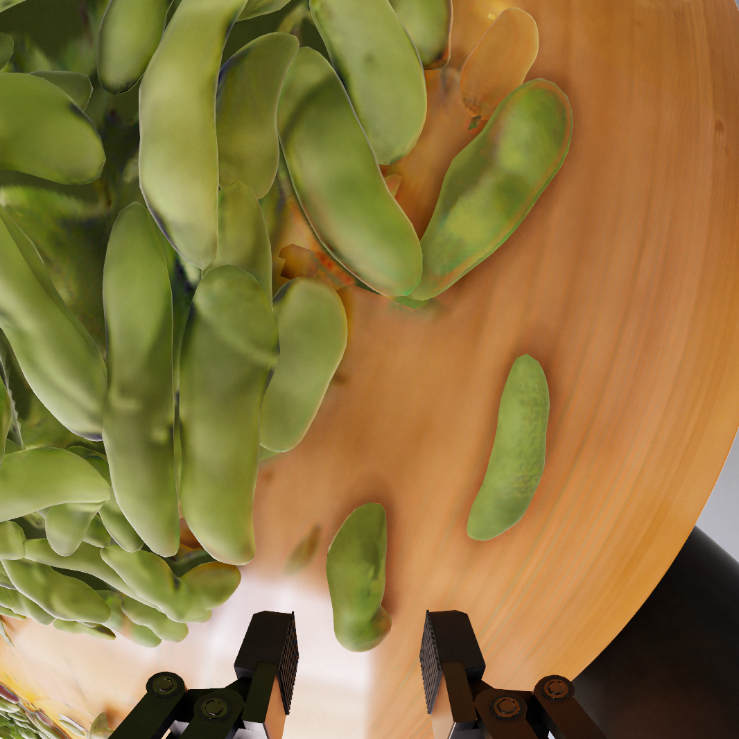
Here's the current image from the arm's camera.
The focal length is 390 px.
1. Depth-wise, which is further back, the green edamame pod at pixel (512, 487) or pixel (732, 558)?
pixel (732, 558)
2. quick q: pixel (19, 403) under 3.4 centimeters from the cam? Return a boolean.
False
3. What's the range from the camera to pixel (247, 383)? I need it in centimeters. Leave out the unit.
5.5
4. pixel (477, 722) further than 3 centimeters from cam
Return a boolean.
True
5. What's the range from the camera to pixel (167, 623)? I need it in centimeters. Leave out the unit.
8.1
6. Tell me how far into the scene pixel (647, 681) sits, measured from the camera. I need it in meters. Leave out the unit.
0.090
